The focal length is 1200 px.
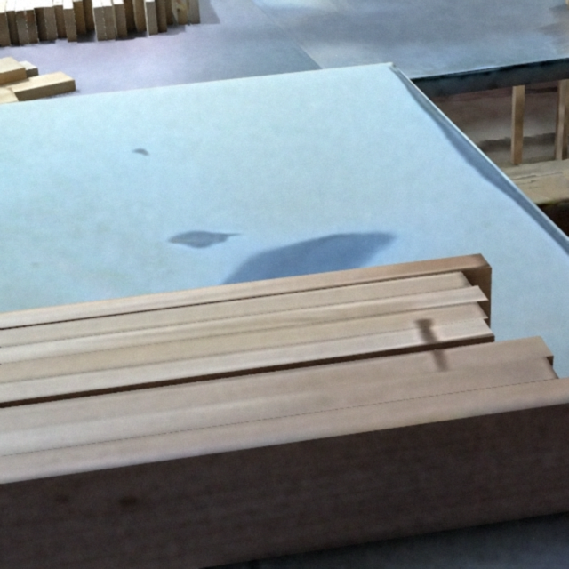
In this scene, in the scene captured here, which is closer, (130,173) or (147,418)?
(147,418)

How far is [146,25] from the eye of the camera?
243.0 centimetres

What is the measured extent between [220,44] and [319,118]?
48.27 inches

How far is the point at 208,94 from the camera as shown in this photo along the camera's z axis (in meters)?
1.227

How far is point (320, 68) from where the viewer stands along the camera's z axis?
214.3cm

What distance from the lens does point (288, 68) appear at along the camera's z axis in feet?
7.047

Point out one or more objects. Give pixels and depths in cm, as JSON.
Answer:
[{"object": "wooden plank", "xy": [439, 364], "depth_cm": 58.3}]

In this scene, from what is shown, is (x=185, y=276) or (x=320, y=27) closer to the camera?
(x=185, y=276)

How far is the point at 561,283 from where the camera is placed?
2.623ft

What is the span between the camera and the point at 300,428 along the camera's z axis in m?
0.543

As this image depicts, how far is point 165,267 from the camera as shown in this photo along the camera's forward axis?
0.857 metres

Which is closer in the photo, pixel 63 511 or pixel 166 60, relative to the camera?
pixel 63 511

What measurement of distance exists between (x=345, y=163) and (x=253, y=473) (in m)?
0.525

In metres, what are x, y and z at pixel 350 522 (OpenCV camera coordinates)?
(0.031, 0.112, 0.565)

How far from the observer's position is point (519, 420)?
0.552 metres

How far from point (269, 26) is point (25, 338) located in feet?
6.161

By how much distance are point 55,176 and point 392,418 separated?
569 mm

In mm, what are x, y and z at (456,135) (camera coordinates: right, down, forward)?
(154, -133, 1073)
